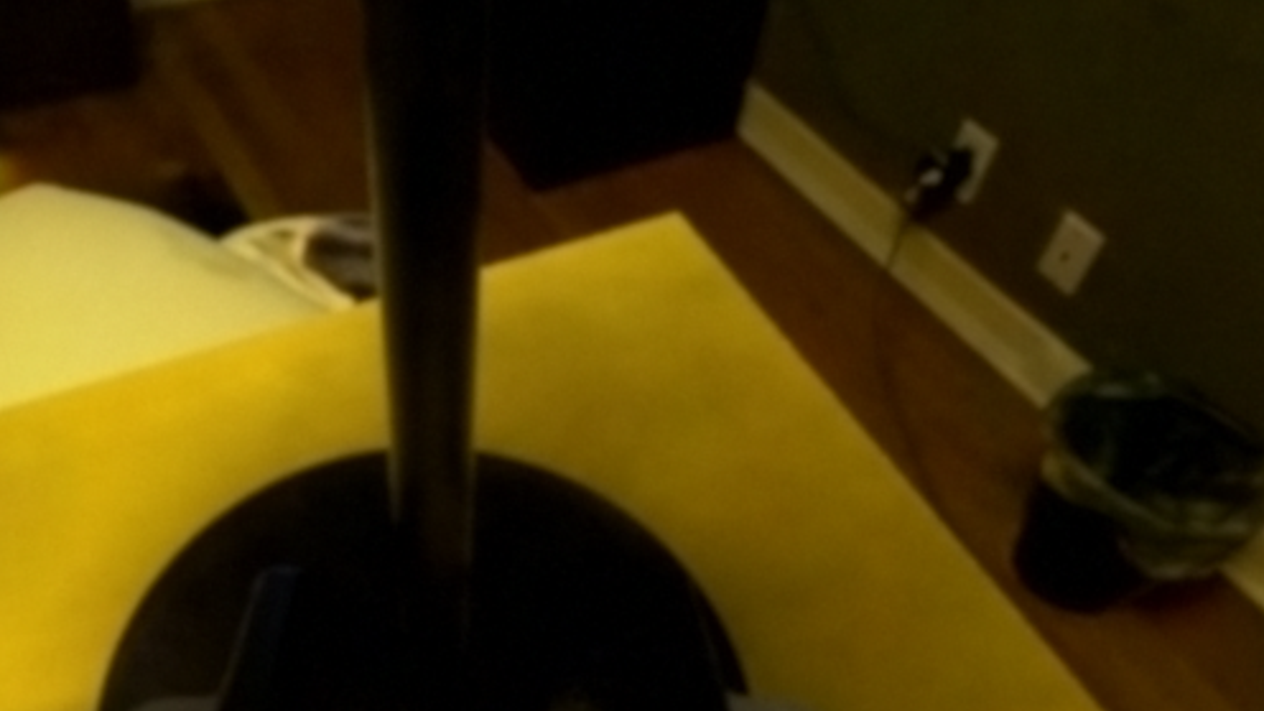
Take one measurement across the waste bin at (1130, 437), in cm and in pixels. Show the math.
Actual size ≈ 32.6 cm
Opposite edges: (1075, 613), (1196, 395)
Size in the image = √((1196 - 1075)² + (613 - 395)²) = 249 px
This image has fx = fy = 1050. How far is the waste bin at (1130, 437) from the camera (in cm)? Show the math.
Depth = focal length · actual size / size in the image = 1050 · 32.6 / 249 = 137.5 cm
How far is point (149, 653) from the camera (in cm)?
19.6
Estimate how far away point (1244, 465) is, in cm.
131.3
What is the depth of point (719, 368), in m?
0.28
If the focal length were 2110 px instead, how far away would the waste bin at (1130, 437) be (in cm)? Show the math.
Depth = focal length · actual size / size in the image = 2110 · 32.6 / 249 = 276.2 cm
